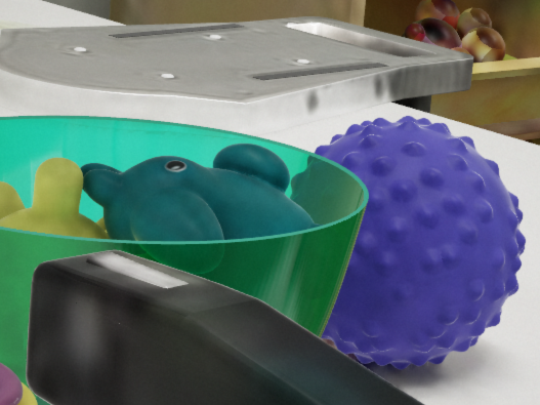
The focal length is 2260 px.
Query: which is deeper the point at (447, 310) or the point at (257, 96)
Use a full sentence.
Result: Looking at the point at (447, 310) and the point at (257, 96), the one further back is the point at (257, 96).
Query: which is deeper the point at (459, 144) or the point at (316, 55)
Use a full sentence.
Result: Looking at the point at (459, 144) and the point at (316, 55), the one further back is the point at (316, 55).
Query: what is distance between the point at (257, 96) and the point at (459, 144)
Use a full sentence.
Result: As the crow flies, the point at (257, 96) to the point at (459, 144) is 0.36 metres.
